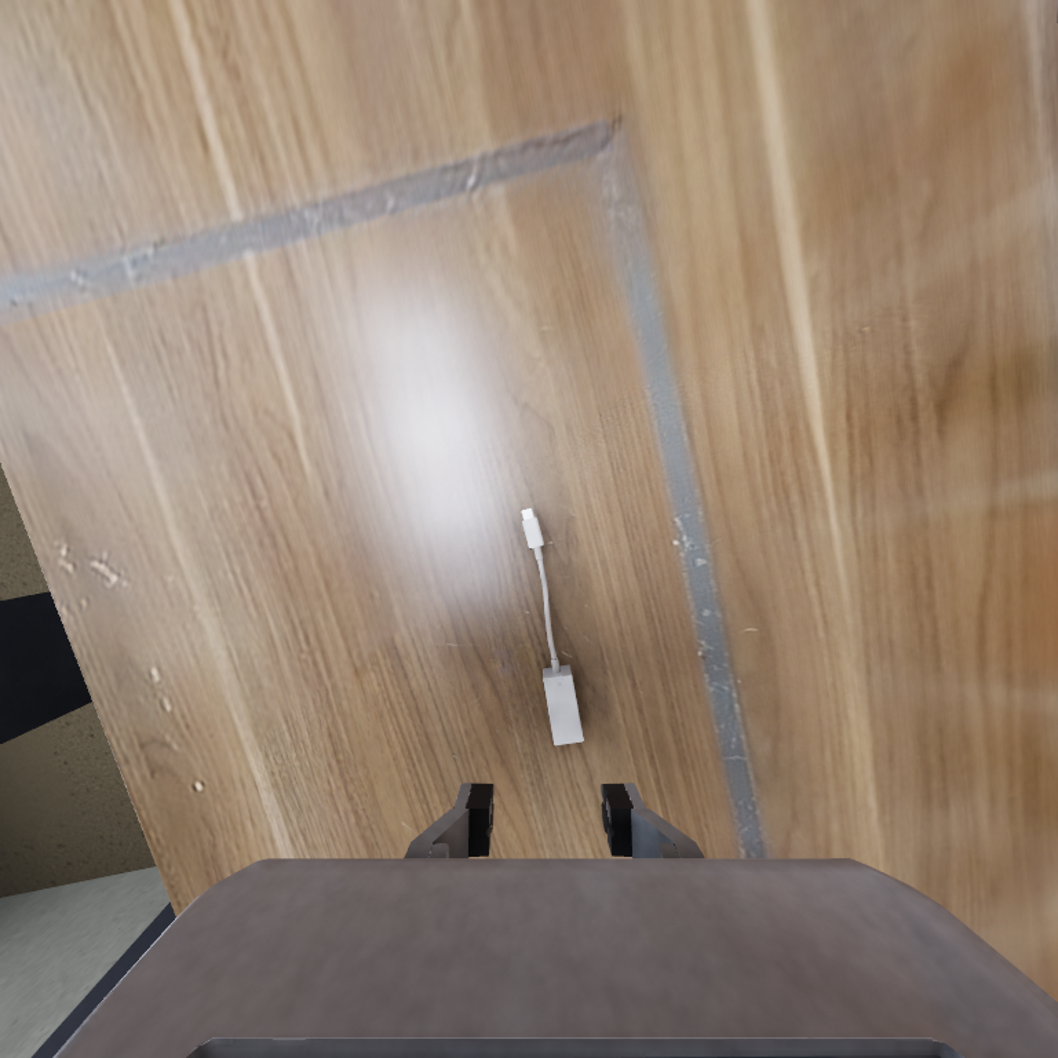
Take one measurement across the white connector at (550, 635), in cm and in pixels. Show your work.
Actual size ≈ 16.5 cm
Endpoints: (529, 508), (569, 743)
Size in the image = √((569 - 529)² + (743 - 508)²) = 238 px
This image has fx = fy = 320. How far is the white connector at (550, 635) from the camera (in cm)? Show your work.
Distance = focal length · actual size / size in the image = 320 · 16.5 / 238 = 22.2 cm
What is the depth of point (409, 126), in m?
0.199
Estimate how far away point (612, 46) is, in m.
0.194
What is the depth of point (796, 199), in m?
0.202
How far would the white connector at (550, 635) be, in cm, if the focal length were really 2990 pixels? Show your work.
Distance = focal length · actual size / size in the image = 2990 · 16.5 / 238 = 207.3 cm
